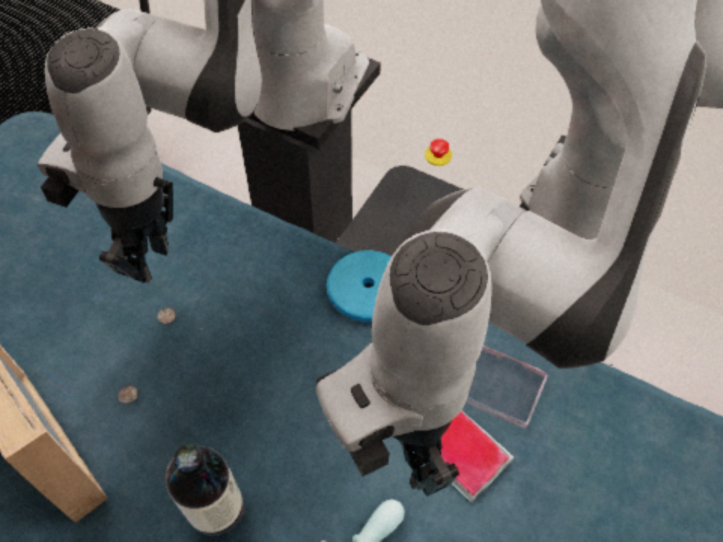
> how far past the dark bottle at x=220, y=512 is the surface at x=297, y=216, depth-wise
The depth gap between the dark bottle at x=220, y=512 and the farther surface at x=297, y=216 is 23.1 inches.
> Is the toy hammer at x=389, y=520 nearer to the point the photo was taken from than the surface at x=642, y=169?
nope
> How much farther from the camera is the surface at x=348, y=60 than the surface at x=536, y=241?
The depth offset of the surface at x=348, y=60 relative to the surface at x=536, y=241 is 27.3 inches.
> The surface at x=347, y=184 or the surface at x=76, y=23: which one is farther away from the camera?
Between the surface at x=76, y=23 and the surface at x=347, y=184, the one that lies farther from the camera is the surface at x=76, y=23.
